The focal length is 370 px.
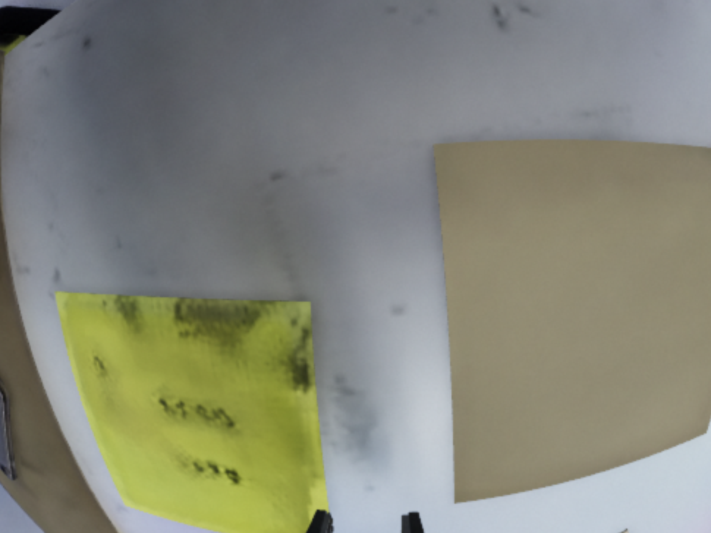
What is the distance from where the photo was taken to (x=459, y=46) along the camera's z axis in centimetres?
13.8

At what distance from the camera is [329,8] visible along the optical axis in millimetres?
140

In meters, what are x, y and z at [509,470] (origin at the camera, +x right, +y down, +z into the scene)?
(0.084, 0.114, 0.172)

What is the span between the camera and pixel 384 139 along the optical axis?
149 millimetres

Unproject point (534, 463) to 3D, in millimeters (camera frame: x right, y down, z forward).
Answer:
(98, 111, 170)

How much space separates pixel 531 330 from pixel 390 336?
2.59 inches

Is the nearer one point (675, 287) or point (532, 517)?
point (675, 287)

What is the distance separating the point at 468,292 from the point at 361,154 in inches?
2.95

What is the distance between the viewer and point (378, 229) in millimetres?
157

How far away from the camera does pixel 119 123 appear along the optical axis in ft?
0.519

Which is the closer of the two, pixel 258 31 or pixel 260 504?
pixel 258 31

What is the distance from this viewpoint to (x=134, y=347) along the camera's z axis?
17.9cm

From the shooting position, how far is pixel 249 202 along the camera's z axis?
0.160 meters

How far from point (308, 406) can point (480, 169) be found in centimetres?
13.6

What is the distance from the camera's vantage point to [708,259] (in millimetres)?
139

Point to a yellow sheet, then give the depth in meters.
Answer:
(225, 385), 0.176 meters

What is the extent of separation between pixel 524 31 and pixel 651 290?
143 mm

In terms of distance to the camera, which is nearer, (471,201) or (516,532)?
(471,201)
